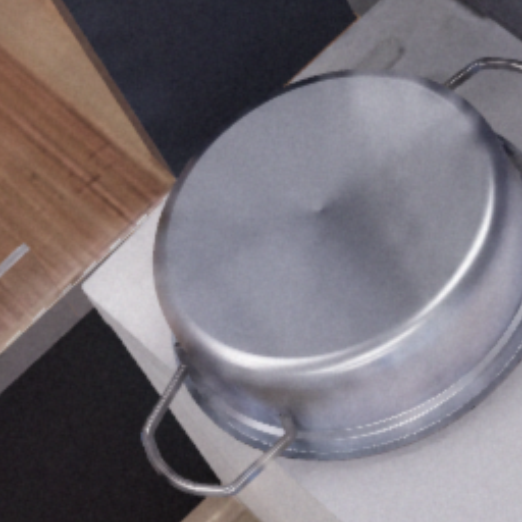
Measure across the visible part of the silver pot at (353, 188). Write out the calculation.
Actual span ~ 9.6 cm
Edges: (344, 460), (370, 69)
Span in pixels = sqrt((370 - 344)**2 + (460 - 69)**2) = 392 px
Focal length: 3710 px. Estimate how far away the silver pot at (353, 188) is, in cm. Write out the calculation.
Depth = focal length * actual span / span in pixels = 3710 * 9.6 / 392 = 90.9 cm
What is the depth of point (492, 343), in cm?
87.0
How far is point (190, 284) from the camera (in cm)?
87.8
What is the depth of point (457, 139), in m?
0.876
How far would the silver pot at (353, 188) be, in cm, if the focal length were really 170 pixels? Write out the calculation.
Depth = focal length * actual span / span in pixels = 170 * 9.6 / 392 = 4.2 cm
